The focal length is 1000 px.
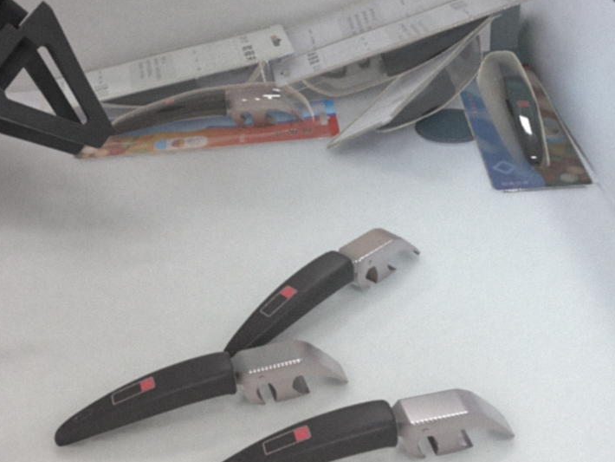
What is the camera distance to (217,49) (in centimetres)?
88.1

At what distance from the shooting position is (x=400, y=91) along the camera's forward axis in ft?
2.661

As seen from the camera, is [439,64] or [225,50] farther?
[225,50]

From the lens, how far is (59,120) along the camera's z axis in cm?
53.4

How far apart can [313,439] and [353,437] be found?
0.020m

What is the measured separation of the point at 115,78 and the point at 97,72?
2.8 centimetres

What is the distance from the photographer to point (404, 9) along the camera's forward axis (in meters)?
0.890

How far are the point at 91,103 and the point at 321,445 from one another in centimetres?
22.2

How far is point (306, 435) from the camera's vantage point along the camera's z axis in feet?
1.609

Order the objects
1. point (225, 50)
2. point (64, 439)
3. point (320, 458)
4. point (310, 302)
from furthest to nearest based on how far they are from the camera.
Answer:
point (225, 50)
point (310, 302)
point (64, 439)
point (320, 458)

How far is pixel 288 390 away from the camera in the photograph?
0.548 metres

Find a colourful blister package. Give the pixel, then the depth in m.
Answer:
(171, 133), 0.822 m

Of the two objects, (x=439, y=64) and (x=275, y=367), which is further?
(x=439, y=64)

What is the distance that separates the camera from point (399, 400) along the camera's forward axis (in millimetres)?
507

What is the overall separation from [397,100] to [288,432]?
360 millimetres

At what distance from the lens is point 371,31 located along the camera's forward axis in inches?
34.37

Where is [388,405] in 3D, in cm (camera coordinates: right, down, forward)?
(4.1, 8.7, 50.0)

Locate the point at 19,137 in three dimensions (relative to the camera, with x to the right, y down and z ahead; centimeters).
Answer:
(-17.3, -5.6, 59.2)
